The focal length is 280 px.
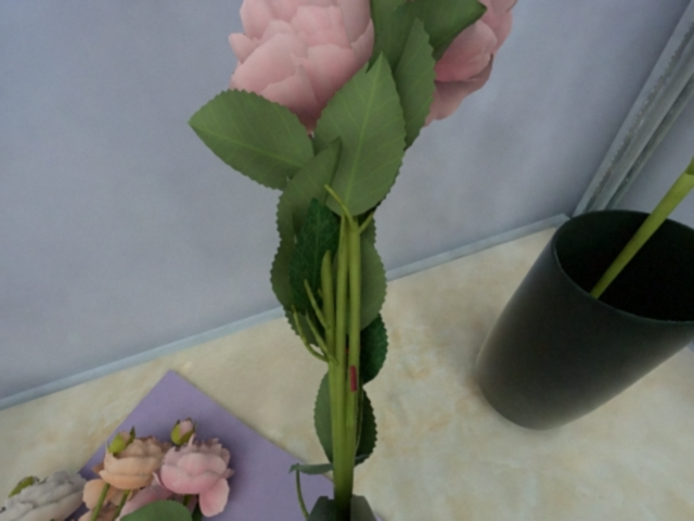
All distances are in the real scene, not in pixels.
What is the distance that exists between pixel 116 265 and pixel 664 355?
44.9cm

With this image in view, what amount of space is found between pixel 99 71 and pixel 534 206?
0.498 meters

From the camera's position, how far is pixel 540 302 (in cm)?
16.4

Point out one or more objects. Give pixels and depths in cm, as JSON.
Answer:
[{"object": "pink peony spray", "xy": [376, 70], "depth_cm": 8.7}, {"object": "pink flowers", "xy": [187, 490], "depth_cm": 26.1}]

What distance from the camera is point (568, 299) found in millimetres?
143

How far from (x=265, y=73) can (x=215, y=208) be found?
0.232m

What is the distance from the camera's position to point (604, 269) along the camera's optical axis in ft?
0.643

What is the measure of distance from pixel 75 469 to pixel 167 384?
12.8 cm

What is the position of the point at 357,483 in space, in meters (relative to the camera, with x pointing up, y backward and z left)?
(-0.221, -0.278, -0.010)

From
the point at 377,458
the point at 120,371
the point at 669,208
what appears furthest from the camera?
the point at 120,371

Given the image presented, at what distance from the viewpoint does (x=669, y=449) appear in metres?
0.247

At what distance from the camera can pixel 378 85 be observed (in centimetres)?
9.0

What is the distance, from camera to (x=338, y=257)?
0.110 meters

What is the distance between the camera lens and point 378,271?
0.382 ft

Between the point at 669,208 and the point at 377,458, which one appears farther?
the point at 377,458

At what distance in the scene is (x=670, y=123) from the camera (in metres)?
0.303

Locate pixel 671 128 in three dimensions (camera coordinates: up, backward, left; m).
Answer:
(0.145, -0.308, -0.357)

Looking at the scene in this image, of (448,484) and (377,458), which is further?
(377,458)
